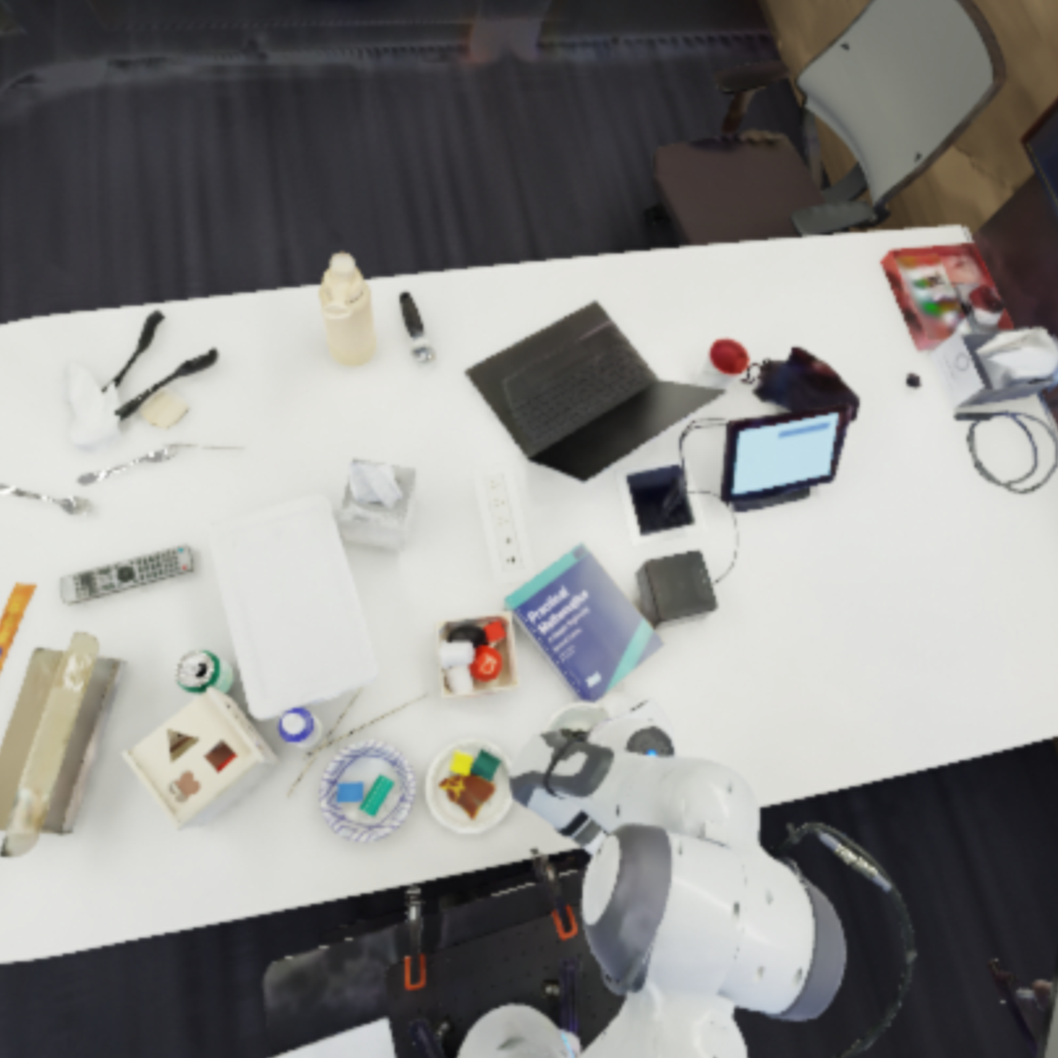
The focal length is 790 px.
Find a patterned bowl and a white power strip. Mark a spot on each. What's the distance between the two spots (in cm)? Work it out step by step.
Patterned bowl: at (369, 829), depth ~ 125.2 cm
White power strip: at (495, 484), depth ~ 152.8 cm
Difference across the image ~ 57.3 cm
Depth difference = 152.8 - 125.2 = 27.6 cm
Total distance = sqrt(difference across the image**2 + depth difference**2) = sqrt(57.3**2 + 27.6**2) = 63.6 cm
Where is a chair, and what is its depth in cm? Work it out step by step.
Pixel: (910, 58)
Edge pixels: (779, 60), (879, 224)
Span in pixels = sqrt((879 - 779)**2 + (224 - 60)**2) = 192 px
True span ~ 54.2 cm
Depth = focal length * true span / span in pixels = 790 * 54.2 / 192 = 223.0 cm
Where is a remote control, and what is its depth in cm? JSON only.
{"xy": [79, 581], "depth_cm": 130.9}
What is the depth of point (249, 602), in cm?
125.1
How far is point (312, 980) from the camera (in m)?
1.068
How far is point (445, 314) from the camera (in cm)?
164.5
